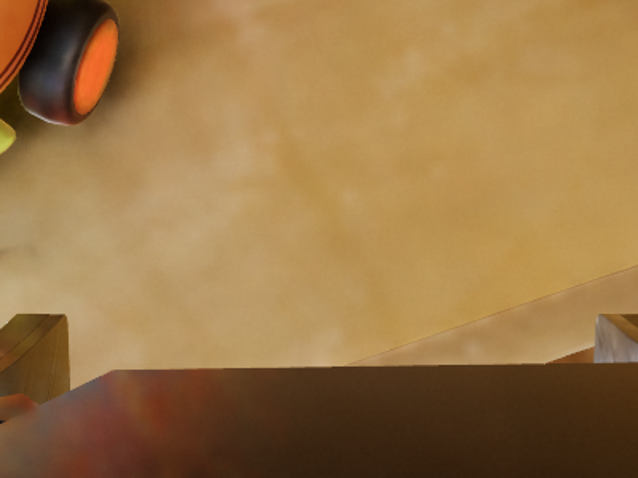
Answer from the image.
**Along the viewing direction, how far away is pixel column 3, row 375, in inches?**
4.6

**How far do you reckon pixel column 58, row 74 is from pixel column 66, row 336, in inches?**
3.2

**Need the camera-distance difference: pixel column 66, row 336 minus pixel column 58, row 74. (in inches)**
-2.5

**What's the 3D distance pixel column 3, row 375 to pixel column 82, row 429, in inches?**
3.9

